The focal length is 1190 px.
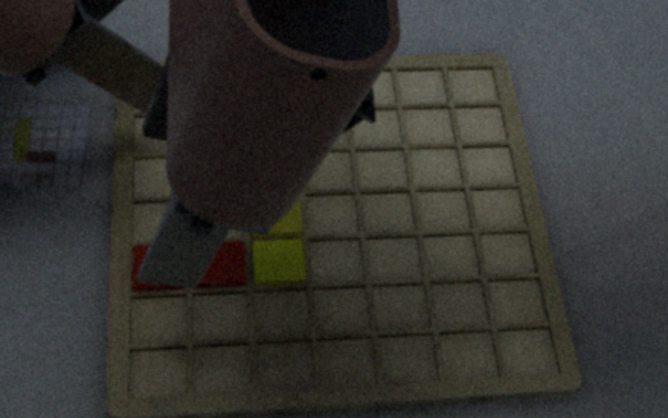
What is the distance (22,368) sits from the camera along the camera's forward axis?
56.8 cm

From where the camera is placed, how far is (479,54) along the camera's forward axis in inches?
27.85

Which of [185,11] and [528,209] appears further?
[528,209]

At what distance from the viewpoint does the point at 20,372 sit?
567 millimetres

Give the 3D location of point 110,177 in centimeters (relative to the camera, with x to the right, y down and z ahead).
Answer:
(-11.9, -1.7, 64.0)

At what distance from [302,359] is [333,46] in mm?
249

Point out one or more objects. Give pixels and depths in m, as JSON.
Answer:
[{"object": "small pattern card", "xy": [14, 141], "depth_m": 0.651}, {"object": "yellow tile", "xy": [273, 264], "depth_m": 0.597}]

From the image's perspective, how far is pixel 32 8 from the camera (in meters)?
0.491

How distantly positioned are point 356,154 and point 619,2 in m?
0.214

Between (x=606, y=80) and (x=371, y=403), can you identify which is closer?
(x=371, y=403)

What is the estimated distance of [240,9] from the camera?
0.348m

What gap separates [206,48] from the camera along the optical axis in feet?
1.247

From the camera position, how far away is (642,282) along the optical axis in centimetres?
61.2

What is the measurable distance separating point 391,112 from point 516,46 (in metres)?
0.098

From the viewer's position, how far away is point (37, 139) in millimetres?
652

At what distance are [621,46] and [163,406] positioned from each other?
1.168ft

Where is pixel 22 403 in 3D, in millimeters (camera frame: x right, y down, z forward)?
(-145, 90, 557)
